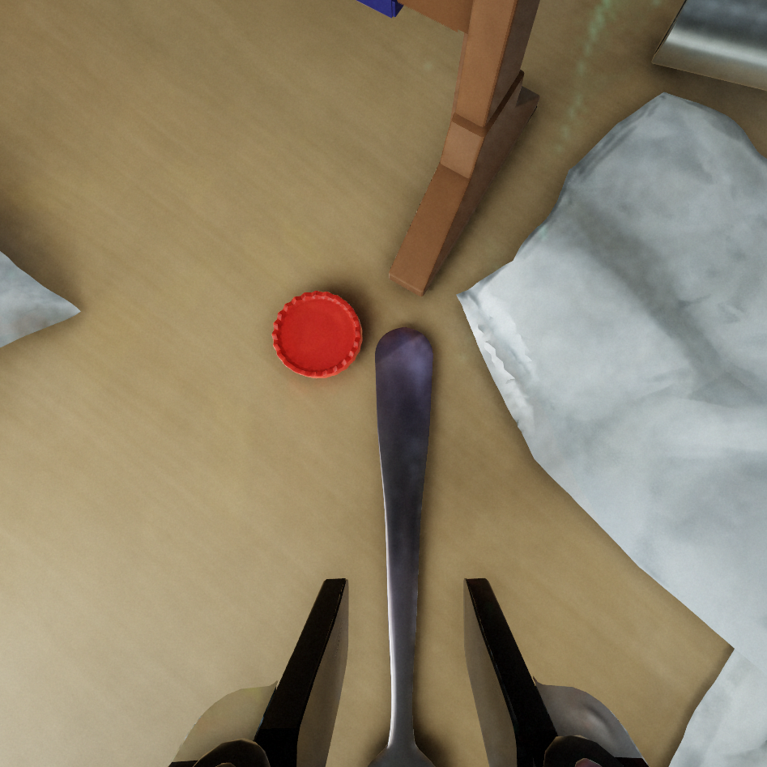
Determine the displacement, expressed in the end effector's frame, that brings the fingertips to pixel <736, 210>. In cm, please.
You'd move 12.9 cm to the right, 13.2 cm up and 2.3 cm forward.
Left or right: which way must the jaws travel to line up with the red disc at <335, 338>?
The answer is left.
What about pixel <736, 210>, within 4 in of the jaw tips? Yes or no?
No
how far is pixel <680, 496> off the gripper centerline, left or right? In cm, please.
9.5 cm to the right, roughly.
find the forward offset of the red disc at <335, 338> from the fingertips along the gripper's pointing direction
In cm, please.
2.1 cm.
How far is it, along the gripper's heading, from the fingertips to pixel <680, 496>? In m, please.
Close to 0.017 m.
